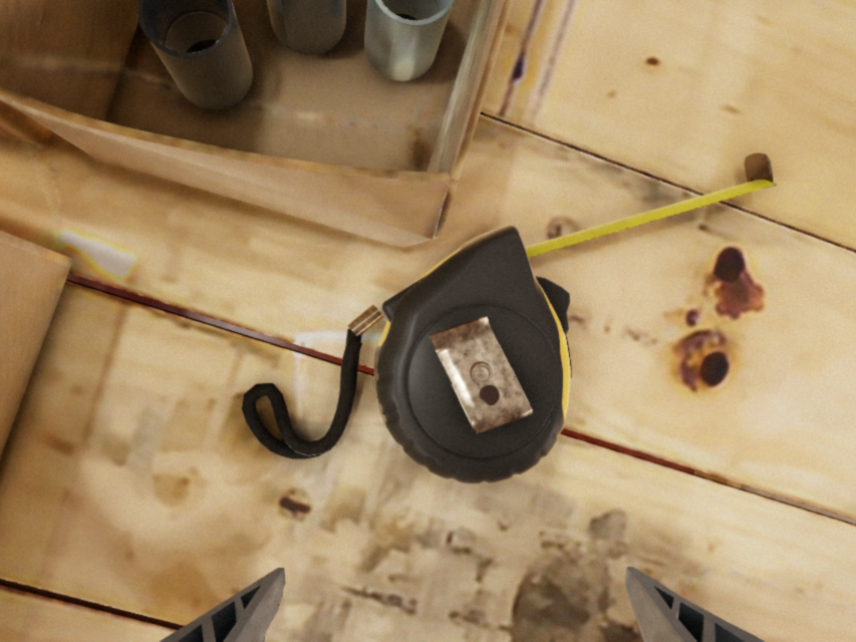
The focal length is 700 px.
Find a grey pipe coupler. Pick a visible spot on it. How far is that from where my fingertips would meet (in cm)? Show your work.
Where the fingertips would meet: at (455, 575), depth ≈ 16.1 cm
Grey pipe coupler: at (172, 22), depth ≈ 23.3 cm
Ahead = object depth - fingertip depth = 23.3 - 16.1 = 7.2 cm
Right of the fingertips ≈ -9.3 cm
Down from the fingertips ≈ -15.8 cm
Distance = √(ahead² + right² + down²) = √(7.2² + (-9.3)² + (-15.8)²) = 19.7 cm
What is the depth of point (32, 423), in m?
0.250
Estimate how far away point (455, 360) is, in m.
0.233
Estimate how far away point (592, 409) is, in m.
0.281
